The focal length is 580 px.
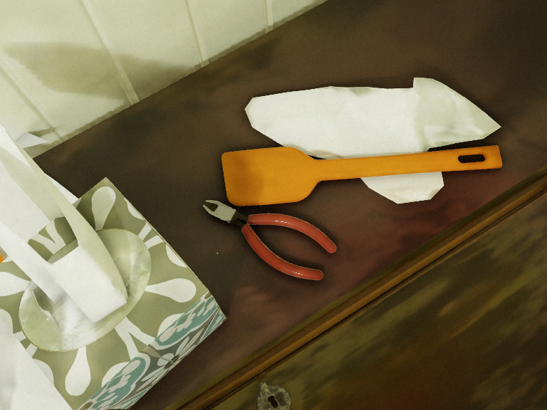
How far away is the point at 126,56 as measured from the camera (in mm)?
545

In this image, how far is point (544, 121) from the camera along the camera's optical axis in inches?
22.00

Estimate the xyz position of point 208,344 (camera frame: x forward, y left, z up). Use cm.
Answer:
(50.0, 5.6, -12.0)

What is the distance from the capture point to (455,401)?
59.6 centimetres

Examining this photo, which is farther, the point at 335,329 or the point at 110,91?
the point at 110,91

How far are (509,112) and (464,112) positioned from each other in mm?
53

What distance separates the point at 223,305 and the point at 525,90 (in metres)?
0.36

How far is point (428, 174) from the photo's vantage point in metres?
0.54

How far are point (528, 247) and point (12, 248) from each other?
1.477 feet

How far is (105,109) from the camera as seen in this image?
0.60 m

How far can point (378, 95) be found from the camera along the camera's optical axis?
54.6cm

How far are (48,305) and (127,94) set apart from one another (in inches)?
11.07

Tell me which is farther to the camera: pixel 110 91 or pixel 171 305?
pixel 110 91

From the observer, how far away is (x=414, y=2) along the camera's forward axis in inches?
23.83

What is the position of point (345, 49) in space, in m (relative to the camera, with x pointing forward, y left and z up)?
(0.589, -0.073, 0.158)

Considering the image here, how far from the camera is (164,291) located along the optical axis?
0.38 m

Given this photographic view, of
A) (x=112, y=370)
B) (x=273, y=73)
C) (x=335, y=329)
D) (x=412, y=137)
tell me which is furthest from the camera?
(x=273, y=73)
